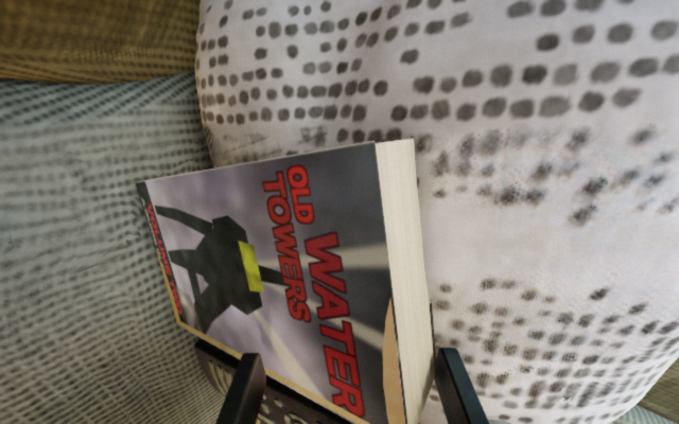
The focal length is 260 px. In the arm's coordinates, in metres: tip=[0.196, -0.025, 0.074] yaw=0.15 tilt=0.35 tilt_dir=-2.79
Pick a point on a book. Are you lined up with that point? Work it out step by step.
Book: at (237, 268)
Where the gripper would land: (354, 331)
Gap right in the picture ≈ -0.054 m
Gap up in the picture ≈ 0.036 m
Picture right, in the arm's axes = (cos(yaw), sin(yaw)) = (cos(0.15), sin(0.15)) = (0.989, 0.149)
Picture up, in the arm's axes = (-sin(yaw), cos(yaw)) = (-0.149, 0.989)
Move = gap right · picture right + gap up · picture up = -0.054 · (0.989, 0.149) + 0.036 · (-0.149, 0.989) = (-0.059, 0.028) m
Goal = tip + move = (0.196, -0.025) + (-0.059, 0.028) = (0.137, 0.003) m
Distance to move = √((-0.059)² + 0.028²) = 0.065 m
Lined up (within 0.02 m)? 0.065 ≥ 0.02, so no
